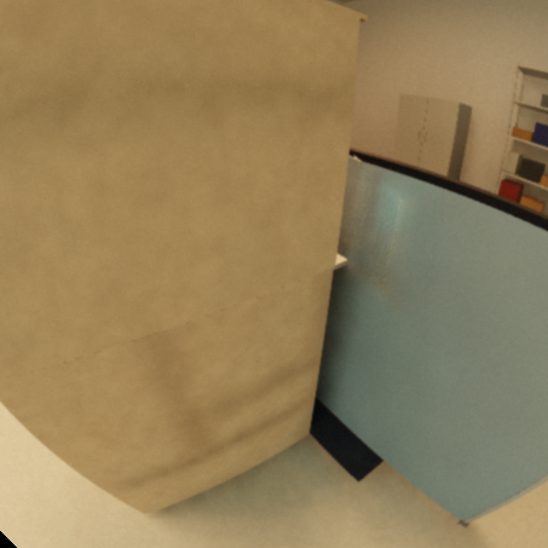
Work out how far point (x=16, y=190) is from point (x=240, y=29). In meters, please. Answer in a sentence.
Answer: My estimate is 0.288 metres.
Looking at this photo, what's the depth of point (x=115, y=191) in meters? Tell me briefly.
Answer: 0.269 metres.
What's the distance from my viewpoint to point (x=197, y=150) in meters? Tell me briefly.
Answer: 0.296 metres or so.
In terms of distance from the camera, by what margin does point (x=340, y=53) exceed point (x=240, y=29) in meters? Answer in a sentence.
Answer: That's about 0.074 metres.
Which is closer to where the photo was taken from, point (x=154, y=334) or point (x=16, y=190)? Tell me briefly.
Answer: Point (x=16, y=190).
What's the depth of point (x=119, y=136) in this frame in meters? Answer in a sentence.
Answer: Point (x=119, y=136) sits about 0.242 metres away.
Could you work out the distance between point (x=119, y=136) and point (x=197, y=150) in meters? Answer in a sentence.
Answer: That's roughly 0.089 metres.
